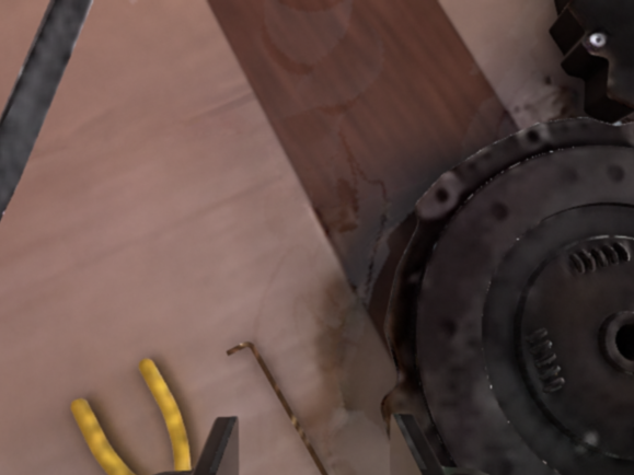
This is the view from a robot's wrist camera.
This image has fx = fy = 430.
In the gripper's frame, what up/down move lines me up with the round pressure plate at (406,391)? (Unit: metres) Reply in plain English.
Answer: The gripper's vertical error to the round pressure plate at (406,391), expressed in its own frame, is 0.013 m down.
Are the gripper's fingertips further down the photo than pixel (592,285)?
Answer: Yes.
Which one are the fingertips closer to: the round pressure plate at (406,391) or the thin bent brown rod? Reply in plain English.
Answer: Pretty sure it's the round pressure plate.
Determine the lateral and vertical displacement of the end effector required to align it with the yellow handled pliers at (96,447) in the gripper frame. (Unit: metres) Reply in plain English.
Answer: It needs 0.118 m to the left and 0.051 m down.
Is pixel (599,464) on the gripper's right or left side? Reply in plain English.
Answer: Right.
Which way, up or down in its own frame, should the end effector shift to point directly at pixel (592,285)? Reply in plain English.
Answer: In the gripper's own frame, pointing straight at pixel (592,285) requires the gripper to move up.
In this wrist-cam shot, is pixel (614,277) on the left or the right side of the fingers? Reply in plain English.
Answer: Right, I think.
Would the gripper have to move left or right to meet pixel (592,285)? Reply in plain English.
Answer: Hmm, right.
